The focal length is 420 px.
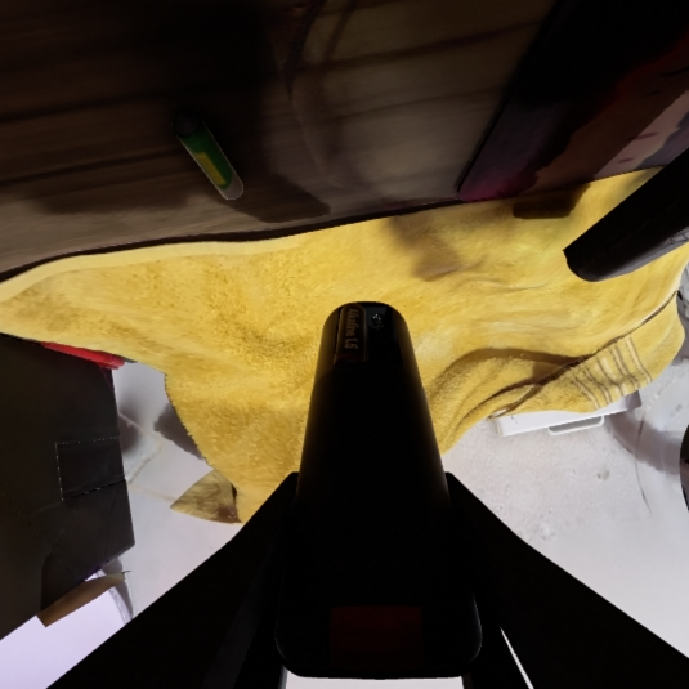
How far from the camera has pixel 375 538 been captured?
7.5 cm

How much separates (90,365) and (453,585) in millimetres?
418

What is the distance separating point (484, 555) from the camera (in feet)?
0.23

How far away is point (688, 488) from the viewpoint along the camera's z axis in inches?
15.91

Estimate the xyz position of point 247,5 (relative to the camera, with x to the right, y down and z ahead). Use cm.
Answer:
(-2.5, -8.9, 11.3)

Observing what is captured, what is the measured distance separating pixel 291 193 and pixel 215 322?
0.10m

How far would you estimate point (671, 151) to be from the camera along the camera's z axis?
239 millimetres

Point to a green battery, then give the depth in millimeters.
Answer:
(191, 139), 142 millimeters

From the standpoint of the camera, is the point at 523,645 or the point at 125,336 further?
the point at 125,336

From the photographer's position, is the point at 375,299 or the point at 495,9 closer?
the point at 495,9

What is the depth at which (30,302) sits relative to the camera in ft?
0.78

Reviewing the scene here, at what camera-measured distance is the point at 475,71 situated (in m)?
0.15

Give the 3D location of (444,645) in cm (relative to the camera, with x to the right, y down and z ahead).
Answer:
(1.6, 4.7, 6.3)

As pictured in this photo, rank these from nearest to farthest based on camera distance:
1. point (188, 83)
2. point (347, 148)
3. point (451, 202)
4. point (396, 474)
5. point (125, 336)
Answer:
point (396, 474) → point (188, 83) → point (347, 148) → point (451, 202) → point (125, 336)

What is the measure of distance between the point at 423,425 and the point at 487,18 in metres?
0.13

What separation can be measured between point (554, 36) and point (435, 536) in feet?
0.52

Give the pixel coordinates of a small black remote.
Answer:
(338, 587)

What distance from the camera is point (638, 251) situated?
187 millimetres

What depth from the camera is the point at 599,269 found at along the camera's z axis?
21.1 centimetres
